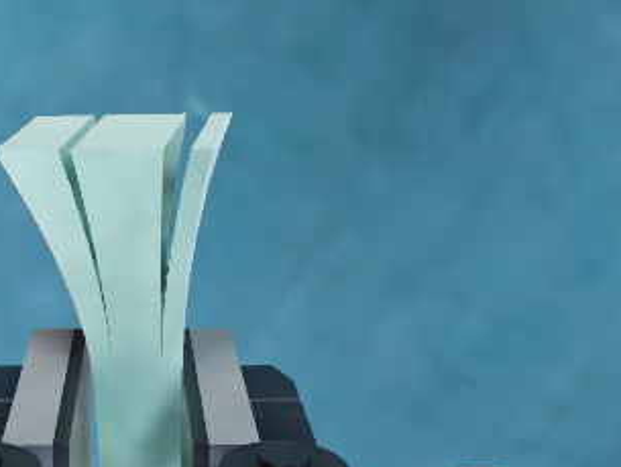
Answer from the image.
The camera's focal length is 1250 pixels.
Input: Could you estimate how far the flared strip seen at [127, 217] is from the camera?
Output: 13.4 cm.
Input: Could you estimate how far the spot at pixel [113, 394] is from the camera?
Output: 14.0 cm.
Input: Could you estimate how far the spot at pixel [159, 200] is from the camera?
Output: 13.4 cm.
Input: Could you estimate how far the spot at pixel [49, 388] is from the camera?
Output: 13.2 cm.
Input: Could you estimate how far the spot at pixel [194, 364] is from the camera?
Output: 14.2 cm.
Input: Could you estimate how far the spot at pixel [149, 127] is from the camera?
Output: 14.3 cm.
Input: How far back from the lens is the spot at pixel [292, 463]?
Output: 11.2 cm.
